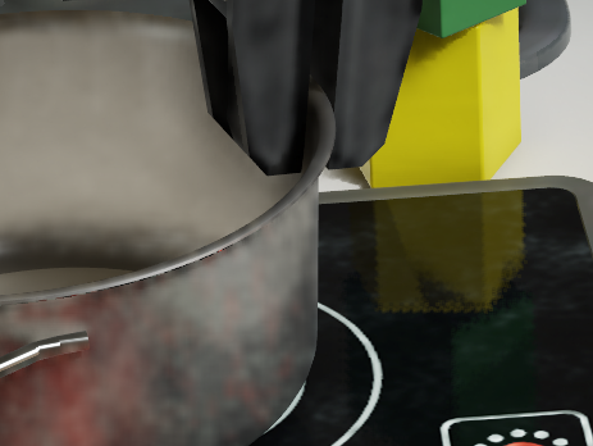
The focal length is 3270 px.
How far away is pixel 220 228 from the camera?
0.664 m

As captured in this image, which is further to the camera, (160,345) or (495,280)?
(495,280)

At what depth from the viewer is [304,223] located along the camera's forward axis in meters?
0.598

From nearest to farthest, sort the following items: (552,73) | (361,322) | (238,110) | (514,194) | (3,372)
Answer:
(3,372), (238,110), (361,322), (514,194), (552,73)

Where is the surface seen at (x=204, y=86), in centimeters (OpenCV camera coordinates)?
(-1.8, -2.6, 63.3)

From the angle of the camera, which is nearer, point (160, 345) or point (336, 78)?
point (160, 345)

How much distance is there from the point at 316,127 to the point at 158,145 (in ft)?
0.210

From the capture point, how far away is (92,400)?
573 millimetres

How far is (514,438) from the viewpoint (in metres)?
0.622

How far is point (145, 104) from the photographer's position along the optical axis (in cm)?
66.3

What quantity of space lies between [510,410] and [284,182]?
63 millimetres

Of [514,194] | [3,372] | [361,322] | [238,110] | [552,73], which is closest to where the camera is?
[3,372]

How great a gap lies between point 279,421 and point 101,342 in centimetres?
7.4

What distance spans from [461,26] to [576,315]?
0.077 meters

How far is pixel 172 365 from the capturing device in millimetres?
577

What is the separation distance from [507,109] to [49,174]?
0.117m

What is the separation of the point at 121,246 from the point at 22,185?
24 millimetres

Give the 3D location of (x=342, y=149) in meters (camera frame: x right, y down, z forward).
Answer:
(0.009, -0.014, 0.623)

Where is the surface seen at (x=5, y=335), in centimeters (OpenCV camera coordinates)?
(-5.0, 1.9, 56.3)

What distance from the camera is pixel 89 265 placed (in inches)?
26.52

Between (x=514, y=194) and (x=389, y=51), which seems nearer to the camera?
(x=389, y=51)

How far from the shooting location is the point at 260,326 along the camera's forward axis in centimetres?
59.0

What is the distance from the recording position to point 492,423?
62.8cm
